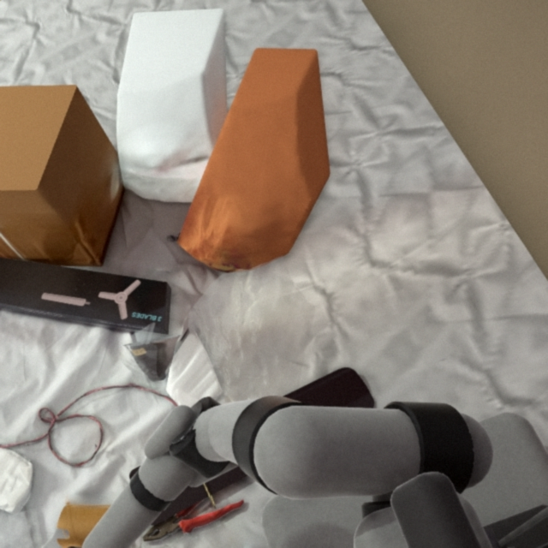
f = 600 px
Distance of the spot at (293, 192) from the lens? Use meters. About 1.43 m.
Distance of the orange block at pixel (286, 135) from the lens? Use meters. About 1.51 m.
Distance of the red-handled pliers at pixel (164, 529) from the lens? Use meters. About 1.15 m.
